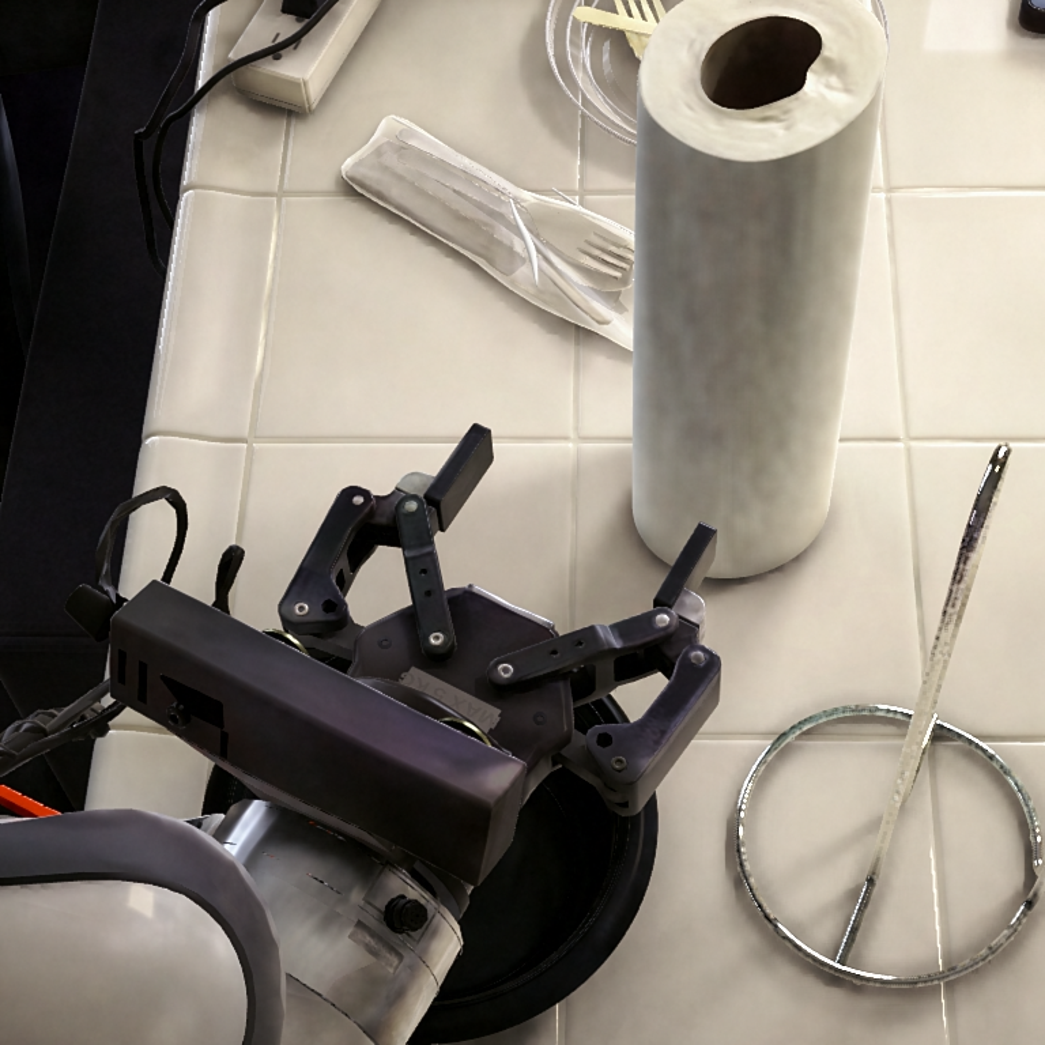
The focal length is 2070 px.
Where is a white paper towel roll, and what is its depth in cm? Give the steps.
Location: (720, 236)
Opposite edges: (634, 285), (858, 290)
Apparent span = √((858 − 634)² + (290 − 285)²) = 224 px
Actual span ≈ 8.6 cm
Depth = focal length × actual span / apparent span = 2070 × 8.6 / 224 = 79.5 cm
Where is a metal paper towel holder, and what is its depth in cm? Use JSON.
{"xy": [942, 651], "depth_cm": 67.9}
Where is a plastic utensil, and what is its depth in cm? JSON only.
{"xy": [626, 22], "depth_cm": 109.6}
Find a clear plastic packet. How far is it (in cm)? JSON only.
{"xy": [576, 276], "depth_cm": 101.1}
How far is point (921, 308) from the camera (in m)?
1.01
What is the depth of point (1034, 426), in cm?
96.8
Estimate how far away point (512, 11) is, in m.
1.13
